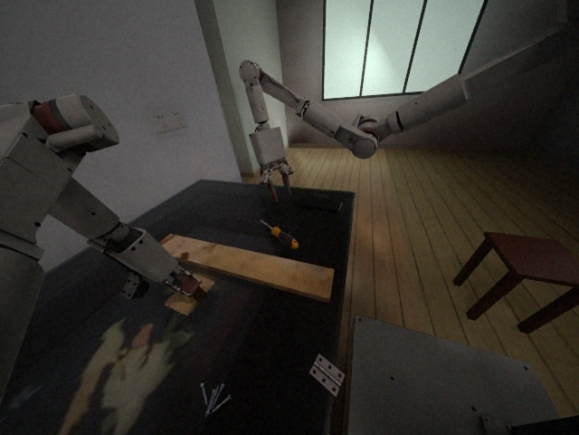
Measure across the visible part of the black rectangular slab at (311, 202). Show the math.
Physical size ≈ 17.7 cm
Opposite edges: (295, 200), (340, 206)
Apparent size = √((340 - 295)² + (206 - 200)²) = 45 px
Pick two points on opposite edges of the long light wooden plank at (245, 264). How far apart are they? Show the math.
Physical size ≈ 8.2 cm
Opposite edges: (242, 279), (249, 251)
Apparent size = √((249 - 242)² + (279 - 251)²) = 29 px
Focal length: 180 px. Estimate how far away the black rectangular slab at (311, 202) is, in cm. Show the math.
Depth = focal length · physical size / apparent size = 180 · 17.7 / 45 = 70.8 cm
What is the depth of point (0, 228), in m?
0.093
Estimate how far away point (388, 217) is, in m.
1.904
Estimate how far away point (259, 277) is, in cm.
44.0
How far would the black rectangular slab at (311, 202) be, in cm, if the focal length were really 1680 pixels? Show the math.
Depth = focal length · physical size / apparent size = 1680 · 17.7 / 45 = 660.8 cm
